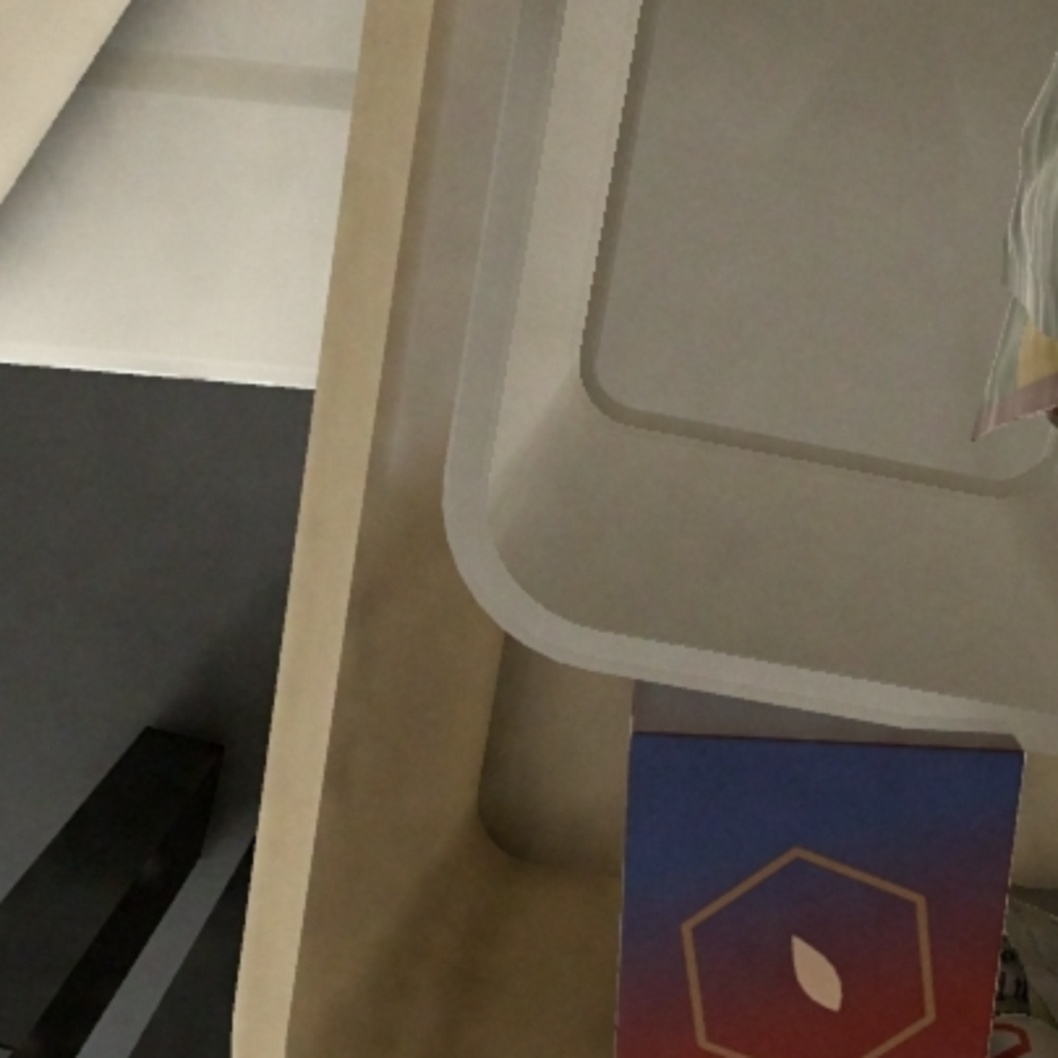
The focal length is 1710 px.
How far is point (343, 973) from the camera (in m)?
0.194
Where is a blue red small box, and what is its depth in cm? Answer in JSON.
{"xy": [751, 910], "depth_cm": 16.3}
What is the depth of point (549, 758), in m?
0.251
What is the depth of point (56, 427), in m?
1.011
